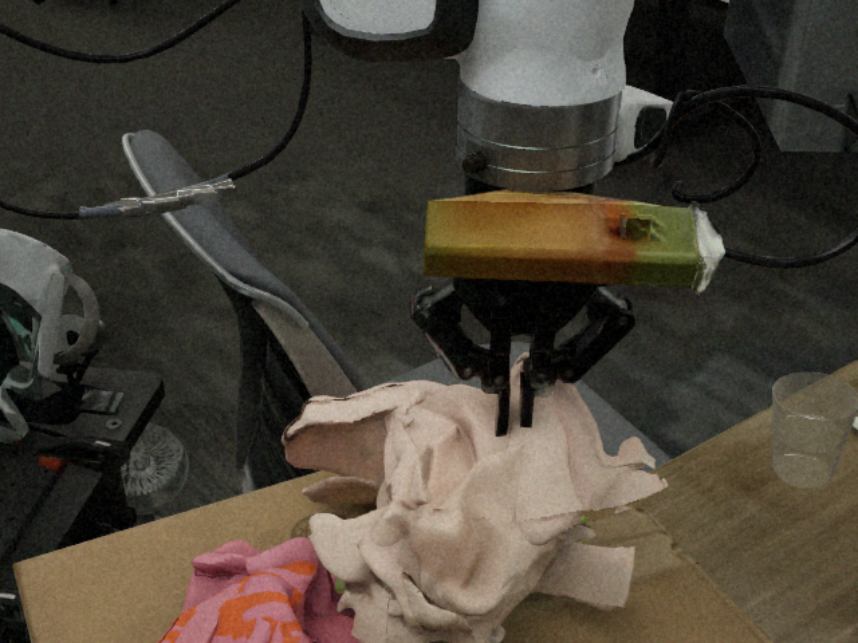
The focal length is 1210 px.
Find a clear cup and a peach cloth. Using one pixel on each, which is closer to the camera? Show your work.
Clear cup: pixel (815, 442), depth: about 127.8 cm
Peach cloth: pixel (492, 515), depth: about 72.0 cm
Comparison: 72.0 < 127.8
Closer: peach cloth
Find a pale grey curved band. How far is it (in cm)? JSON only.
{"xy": [83, 336], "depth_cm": 135.7}
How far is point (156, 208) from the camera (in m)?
0.850
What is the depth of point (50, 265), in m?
1.271
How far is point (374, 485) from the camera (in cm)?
87.8
